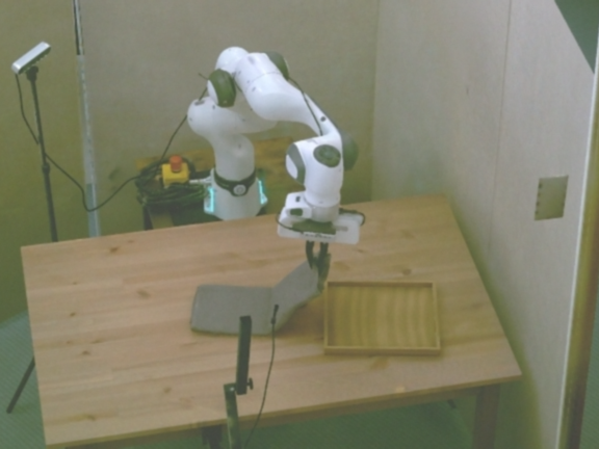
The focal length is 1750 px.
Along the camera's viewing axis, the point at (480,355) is 4.40 metres out.
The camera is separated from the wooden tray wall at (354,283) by 4.58 metres.
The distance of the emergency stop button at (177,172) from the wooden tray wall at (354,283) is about 0.80 metres.
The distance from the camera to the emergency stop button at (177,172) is 5.12 metres.
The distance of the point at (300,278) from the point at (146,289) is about 0.43 metres.
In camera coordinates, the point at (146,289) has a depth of 4.59 metres.
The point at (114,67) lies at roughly 5.21 metres from the camera.
